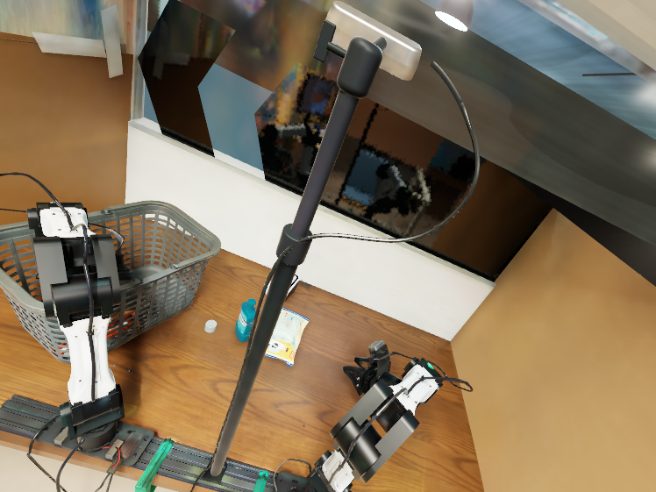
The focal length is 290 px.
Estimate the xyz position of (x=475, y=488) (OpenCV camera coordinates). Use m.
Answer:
(0.473, 0.766, 0.847)

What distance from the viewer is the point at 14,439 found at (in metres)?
0.675

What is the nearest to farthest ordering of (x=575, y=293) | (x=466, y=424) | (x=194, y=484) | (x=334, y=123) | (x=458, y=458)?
1. (x=334, y=123)
2. (x=194, y=484)
3. (x=575, y=293)
4. (x=458, y=458)
5. (x=466, y=424)

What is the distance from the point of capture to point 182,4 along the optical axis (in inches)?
38.65

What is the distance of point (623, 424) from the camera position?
21.60 inches

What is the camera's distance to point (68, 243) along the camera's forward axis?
532 millimetres

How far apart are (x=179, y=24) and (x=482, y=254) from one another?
53.73 inches

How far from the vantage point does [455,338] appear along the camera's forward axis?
1335mm

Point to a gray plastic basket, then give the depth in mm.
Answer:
(165, 299), 885 mm

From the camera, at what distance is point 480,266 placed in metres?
1.195

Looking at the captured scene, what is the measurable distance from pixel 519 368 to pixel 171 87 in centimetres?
154.5

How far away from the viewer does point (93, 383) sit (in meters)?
0.590

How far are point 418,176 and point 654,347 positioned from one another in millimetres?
804

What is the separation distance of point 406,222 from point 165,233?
87.3 centimetres

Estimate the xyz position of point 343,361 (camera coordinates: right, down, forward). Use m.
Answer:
(0.071, 0.433, 1.078)

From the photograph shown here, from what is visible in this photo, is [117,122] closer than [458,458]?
No

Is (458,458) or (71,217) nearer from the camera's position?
(71,217)

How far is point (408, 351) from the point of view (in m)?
1.228
